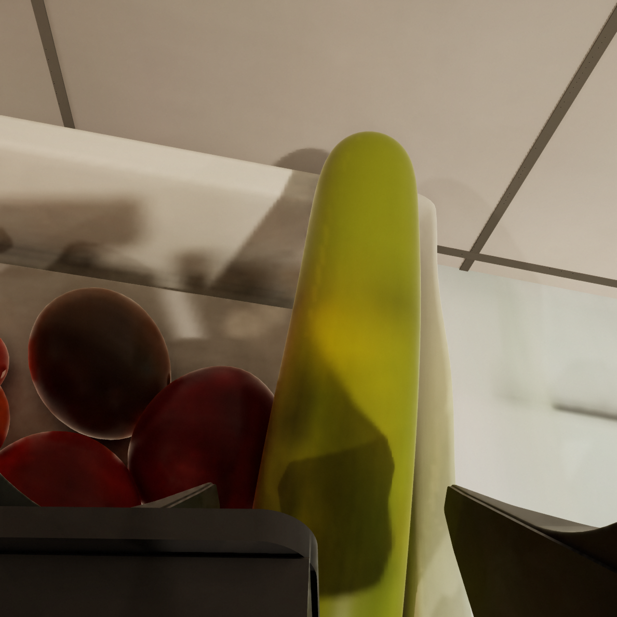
Length of the straight line joining the green cucumber at (329, 418) and pixel (161, 422), in millimeters?
=> 88
Pixel (161, 422) nearer to the lens than the green cucumber at (329, 418)? (yes/no)
=> no
I'd like the distance from the camera to pixel (412, 288). Give it in millimeters.
=> 228
Which has the lower depth value, pixel (381, 530) or pixel (294, 311)?
=> pixel (381, 530)
How far is the tomato at (106, 368) from me, looking through this camera, in millimeters?
=> 251
Looking at this photo, what's the depth of pixel (256, 395), in millimeters?
=> 244
How far does the camera sit from pixel (374, 411), in millimeters?
=> 192
Please give distance of pixel (294, 311) from the tomato at (106, 368). Give it in millimeters.
=> 103
